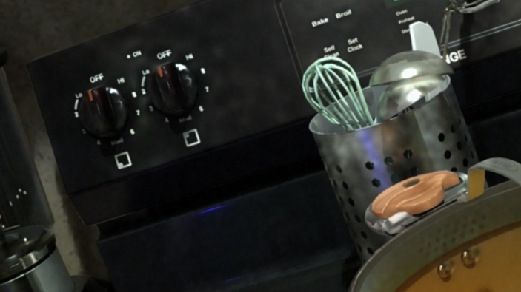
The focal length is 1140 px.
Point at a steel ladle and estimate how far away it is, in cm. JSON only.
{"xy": [422, 61], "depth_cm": 83.0}
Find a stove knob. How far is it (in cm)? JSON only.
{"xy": [111, 106], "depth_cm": 110.4}
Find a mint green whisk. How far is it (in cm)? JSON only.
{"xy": [316, 69], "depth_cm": 86.8}
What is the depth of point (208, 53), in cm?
108.8
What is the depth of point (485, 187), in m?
0.920
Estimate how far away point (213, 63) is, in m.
1.086
